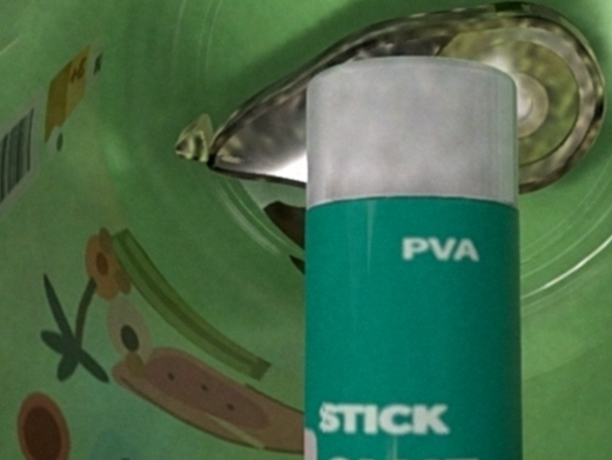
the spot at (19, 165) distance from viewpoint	6.6 inches.
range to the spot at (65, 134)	7.5 inches.
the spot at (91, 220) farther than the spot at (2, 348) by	1.5 inches.
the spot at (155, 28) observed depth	8.8 inches.
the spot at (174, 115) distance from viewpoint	9.2 inches.
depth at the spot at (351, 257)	4.3 inches.
